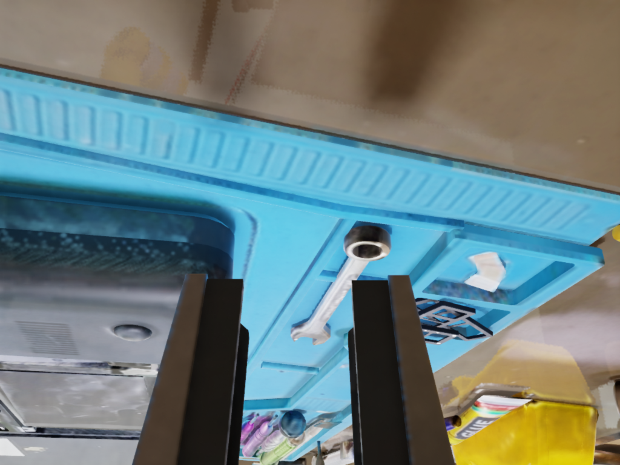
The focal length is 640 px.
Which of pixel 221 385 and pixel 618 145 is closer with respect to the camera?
pixel 221 385

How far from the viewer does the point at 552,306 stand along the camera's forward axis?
0.860 ft

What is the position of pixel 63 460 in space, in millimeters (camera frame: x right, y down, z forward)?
(-153, 142, 400)

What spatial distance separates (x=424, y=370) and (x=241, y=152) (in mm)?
81

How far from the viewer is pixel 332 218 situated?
199 mm

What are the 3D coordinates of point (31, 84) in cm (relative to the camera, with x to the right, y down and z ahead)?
(-6.5, -3.4, 14.9)

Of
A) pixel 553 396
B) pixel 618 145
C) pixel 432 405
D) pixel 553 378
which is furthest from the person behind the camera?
pixel 553 396

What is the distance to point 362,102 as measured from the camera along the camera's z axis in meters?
0.16

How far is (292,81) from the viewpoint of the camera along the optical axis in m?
0.15

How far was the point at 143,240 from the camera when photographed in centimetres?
18.4

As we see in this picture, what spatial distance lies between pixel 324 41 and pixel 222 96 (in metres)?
0.03

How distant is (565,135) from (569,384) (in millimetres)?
234

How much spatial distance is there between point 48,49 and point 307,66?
5.8 cm

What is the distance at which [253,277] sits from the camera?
9.33 inches

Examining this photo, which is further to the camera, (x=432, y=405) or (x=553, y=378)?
(x=553, y=378)

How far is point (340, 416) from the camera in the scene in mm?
407

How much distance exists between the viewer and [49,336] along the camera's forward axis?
0.21 m
